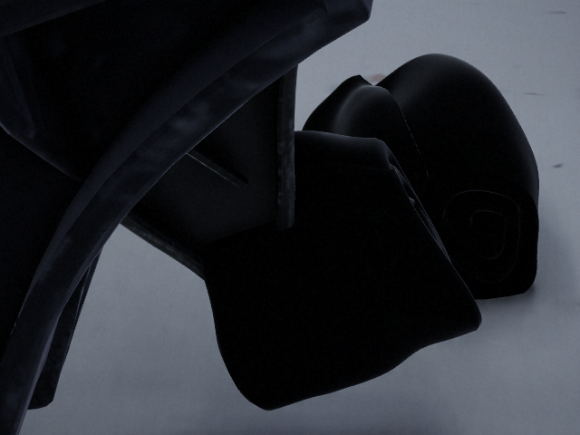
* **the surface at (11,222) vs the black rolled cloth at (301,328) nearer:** surface at (11,222)
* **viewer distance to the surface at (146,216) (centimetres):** 47
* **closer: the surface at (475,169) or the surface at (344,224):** surface at (344,224)
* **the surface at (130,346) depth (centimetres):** 59
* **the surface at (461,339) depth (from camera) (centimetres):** 60
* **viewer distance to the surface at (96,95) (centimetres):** 22
